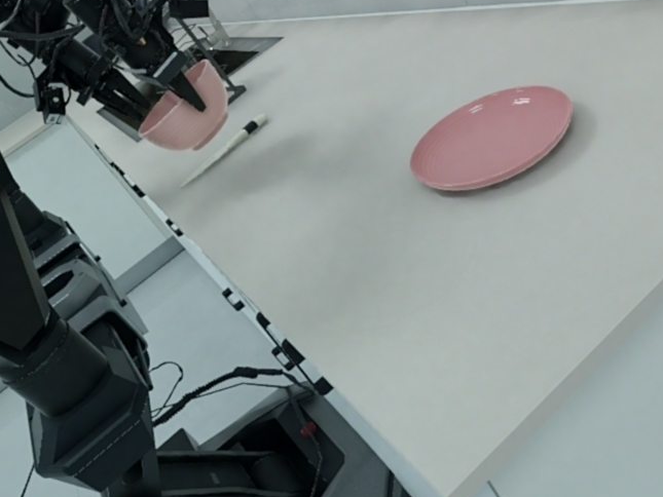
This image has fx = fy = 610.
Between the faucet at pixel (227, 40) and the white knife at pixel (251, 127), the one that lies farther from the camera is the faucet.
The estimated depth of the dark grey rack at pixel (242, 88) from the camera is 131.2 centimeters.
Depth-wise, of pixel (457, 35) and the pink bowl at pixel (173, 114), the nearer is the pink bowl at pixel (173, 114).
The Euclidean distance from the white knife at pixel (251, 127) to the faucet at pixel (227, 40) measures 84.4 centimeters.
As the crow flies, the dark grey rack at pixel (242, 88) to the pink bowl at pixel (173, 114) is 50.9 centimeters.
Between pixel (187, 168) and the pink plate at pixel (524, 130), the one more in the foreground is the pink plate at pixel (524, 130).
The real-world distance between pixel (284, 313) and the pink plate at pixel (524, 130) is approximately 31.5 centimeters.
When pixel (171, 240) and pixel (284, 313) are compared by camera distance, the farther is pixel (171, 240).
